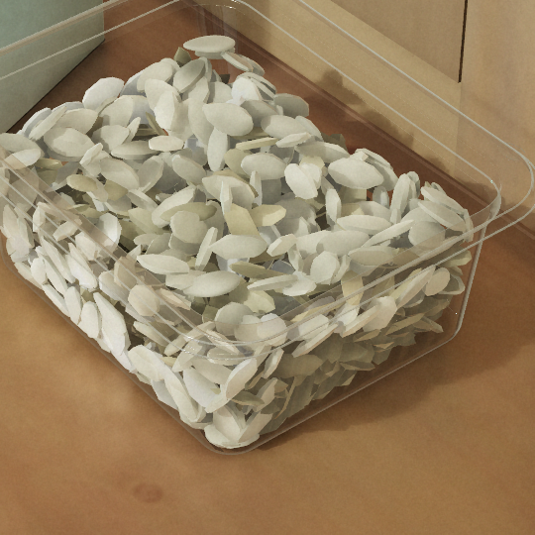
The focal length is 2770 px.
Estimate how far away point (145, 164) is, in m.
0.949
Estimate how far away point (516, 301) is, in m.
0.939
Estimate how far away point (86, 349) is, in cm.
92.8
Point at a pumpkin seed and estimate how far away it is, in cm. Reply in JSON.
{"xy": [216, 41], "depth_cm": 97.5}
